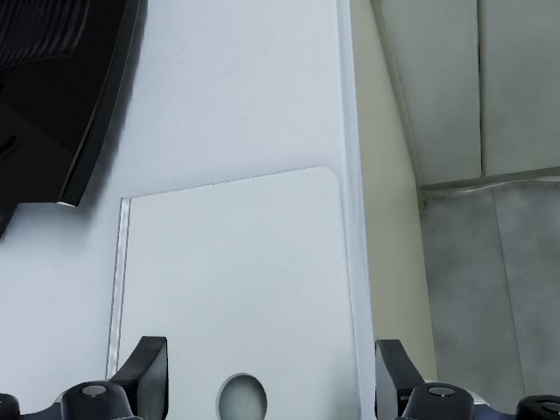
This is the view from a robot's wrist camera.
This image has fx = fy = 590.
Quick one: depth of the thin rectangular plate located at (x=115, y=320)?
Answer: It's about 0.232 m away.
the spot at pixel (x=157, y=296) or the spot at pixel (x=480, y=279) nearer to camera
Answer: It looks like the spot at pixel (x=157, y=296) is nearer.
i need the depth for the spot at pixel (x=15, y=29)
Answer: I'd estimate 0.295 m.
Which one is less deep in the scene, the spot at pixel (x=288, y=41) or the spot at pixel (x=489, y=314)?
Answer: The spot at pixel (x=288, y=41) is nearer the lens.
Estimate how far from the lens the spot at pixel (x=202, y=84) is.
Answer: Estimated at 0.300 m.
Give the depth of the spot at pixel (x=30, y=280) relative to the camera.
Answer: It's about 0.285 m away.
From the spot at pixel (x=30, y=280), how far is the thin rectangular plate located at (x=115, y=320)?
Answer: That's roughly 0.077 m.
